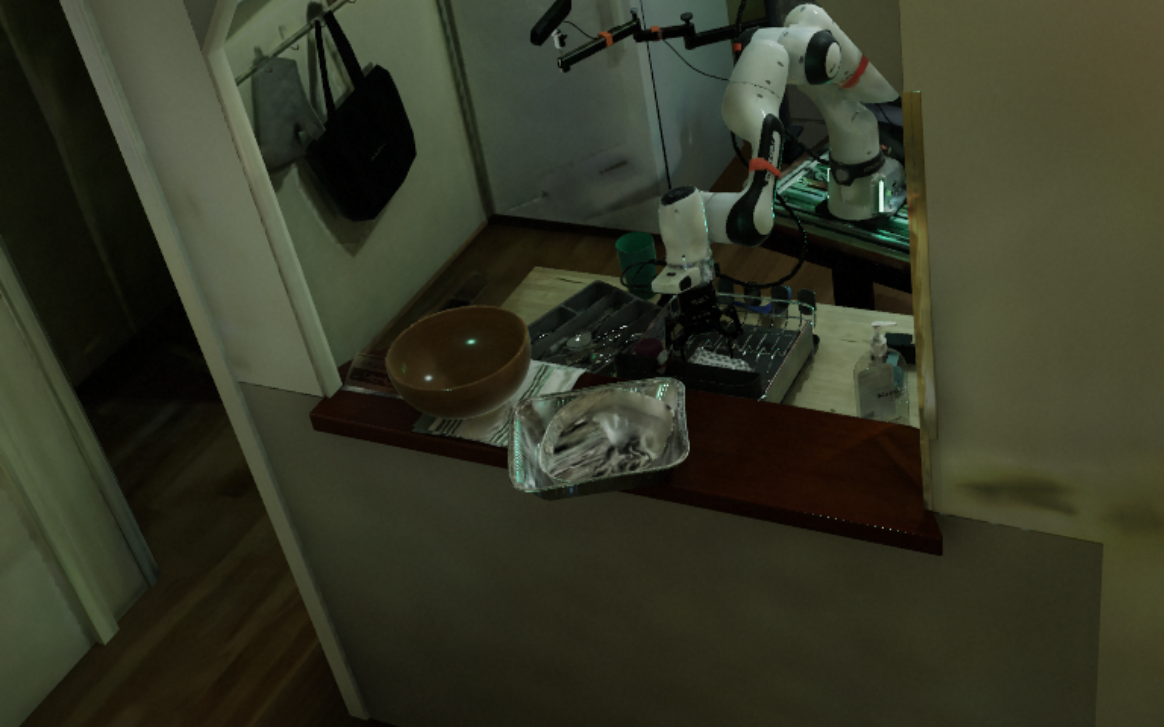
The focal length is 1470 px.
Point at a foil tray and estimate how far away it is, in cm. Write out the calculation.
Location: (534, 414)
Edge pixels: (507, 452), (686, 426)
Apparent size = √((686 - 507)² + (452 - 426)²) = 181 px
Real size ≈ 32.0 cm
Distance = focal length · real size / apparent size = 1470 · 32.0 / 181 = 259.9 cm
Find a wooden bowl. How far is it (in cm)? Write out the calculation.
Location: (461, 347)
Edge pixels: (394, 385), (530, 340)
Apparent size = √((530 - 394)² + (385 - 340)²) = 143 px
Real size ≈ 26.6 cm
Distance = focal length · real size / apparent size = 1470 · 26.6 / 143 = 273.4 cm
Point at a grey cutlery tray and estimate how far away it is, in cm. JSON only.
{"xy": [594, 294], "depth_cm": 334.8}
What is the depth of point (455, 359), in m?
2.918
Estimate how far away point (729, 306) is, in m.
2.829
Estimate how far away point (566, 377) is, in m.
2.848
